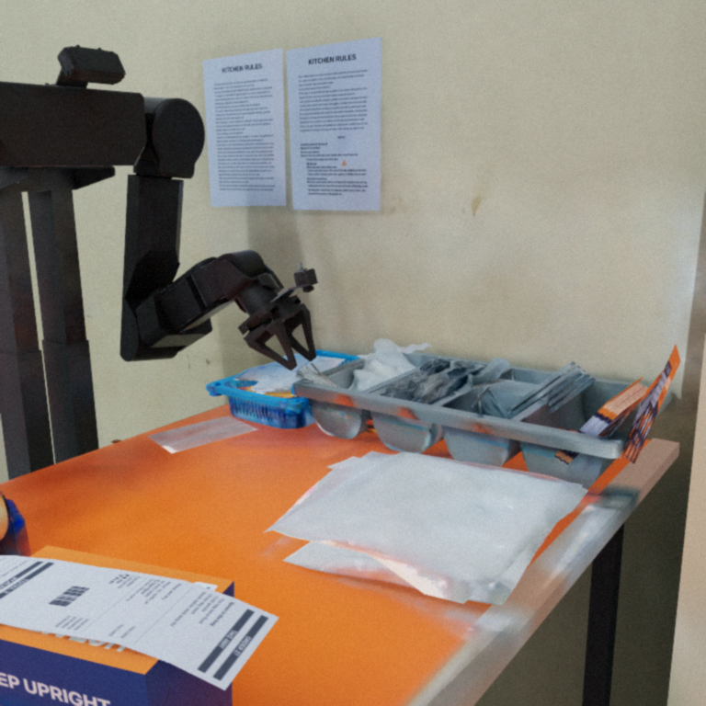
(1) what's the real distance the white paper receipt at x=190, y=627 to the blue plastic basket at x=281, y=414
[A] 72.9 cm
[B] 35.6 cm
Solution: A
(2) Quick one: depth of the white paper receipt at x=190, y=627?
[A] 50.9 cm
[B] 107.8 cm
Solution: A
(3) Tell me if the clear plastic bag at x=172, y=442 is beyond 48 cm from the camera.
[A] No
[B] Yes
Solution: B
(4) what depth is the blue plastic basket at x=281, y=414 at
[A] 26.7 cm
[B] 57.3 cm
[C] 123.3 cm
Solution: C
